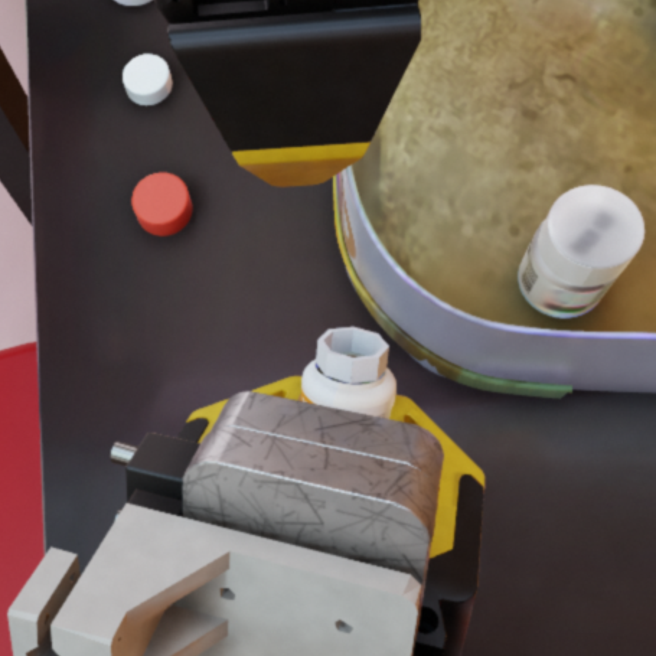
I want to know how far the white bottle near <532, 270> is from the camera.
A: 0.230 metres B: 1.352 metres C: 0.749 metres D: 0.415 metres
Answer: D
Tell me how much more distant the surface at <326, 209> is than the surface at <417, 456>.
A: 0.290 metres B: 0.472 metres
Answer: A
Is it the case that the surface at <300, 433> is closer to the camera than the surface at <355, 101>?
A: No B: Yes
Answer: B
